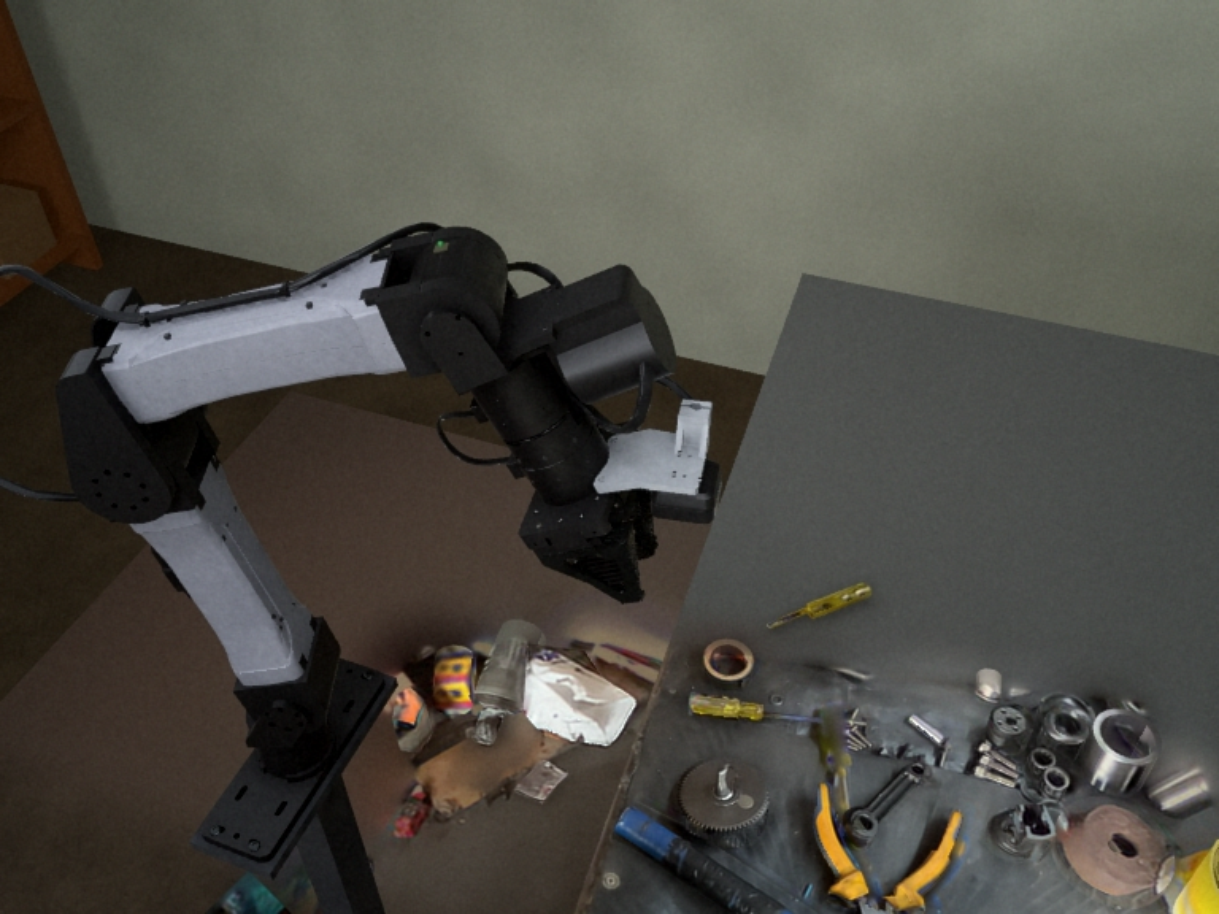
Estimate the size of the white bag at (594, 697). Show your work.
Real size ≈ 21.9 cm
Edge pixels: (525, 688), (636, 703)
Size in pixels = √((636 - 525)² + (703 - 688)²) = 112 px
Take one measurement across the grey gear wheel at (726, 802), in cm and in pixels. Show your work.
Real size ≈ 7.9 cm
Edge pixels: (676, 802), (769, 802)
Size in pixels = 769 - 676 = 93 px
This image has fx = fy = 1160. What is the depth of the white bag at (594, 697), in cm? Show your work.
Distance = focal length × real size / size in pixels = 1160 × 21.9 / 112 = 226.8 cm
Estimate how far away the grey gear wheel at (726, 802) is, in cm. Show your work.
Distance = focal length × real size / size in pixels = 1160 × 7.9 / 93 = 98.5 cm
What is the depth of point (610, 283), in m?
0.69
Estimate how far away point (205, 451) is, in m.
0.81
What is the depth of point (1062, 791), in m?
0.97
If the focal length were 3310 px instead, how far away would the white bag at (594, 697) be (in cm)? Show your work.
Distance = focal length × real size / size in pixels = 3310 × 21.9 / 112 = 647.2 cm
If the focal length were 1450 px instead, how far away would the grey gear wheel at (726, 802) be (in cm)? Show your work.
Distance = focal length × real size / size in pixels = 1450 × 7.9 / 93 = 123.2 cm
